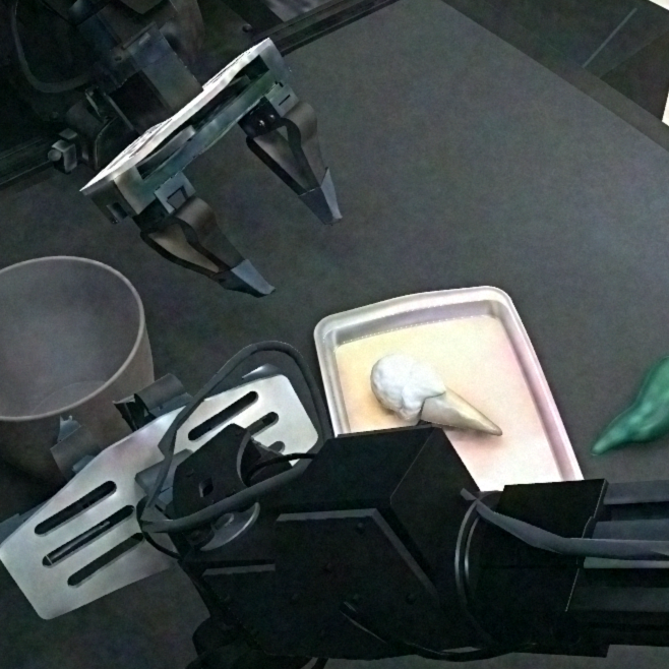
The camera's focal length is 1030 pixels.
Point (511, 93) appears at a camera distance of 91.4cm.
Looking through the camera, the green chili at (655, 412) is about 67.1cm away.
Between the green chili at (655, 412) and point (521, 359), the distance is 10.2cm.
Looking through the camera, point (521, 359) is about 72.5cm away.
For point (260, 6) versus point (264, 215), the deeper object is point (260, 6).
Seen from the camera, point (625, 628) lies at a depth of 27.1cm.
